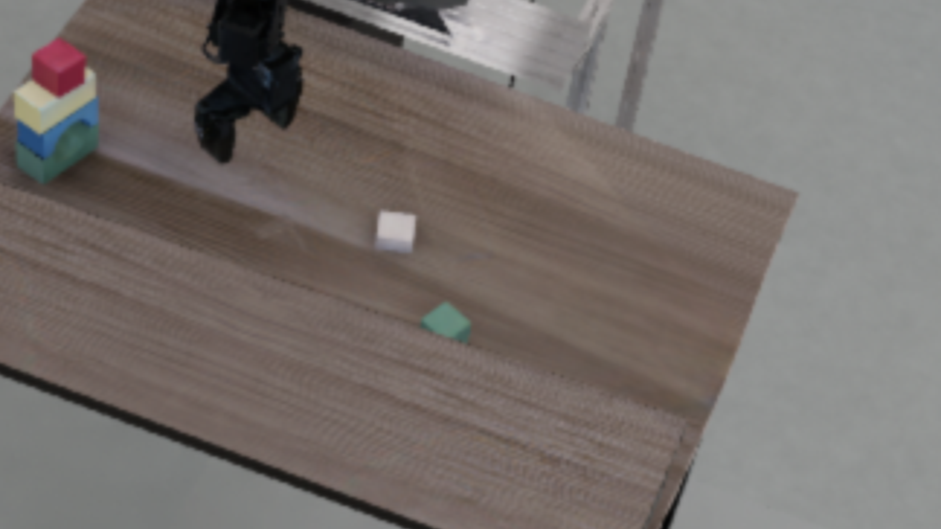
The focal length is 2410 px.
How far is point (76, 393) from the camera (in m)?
1.657
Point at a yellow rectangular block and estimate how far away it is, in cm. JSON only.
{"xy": [36, 100], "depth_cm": 188.5}
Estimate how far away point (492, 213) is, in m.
2.018
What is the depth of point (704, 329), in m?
1.977
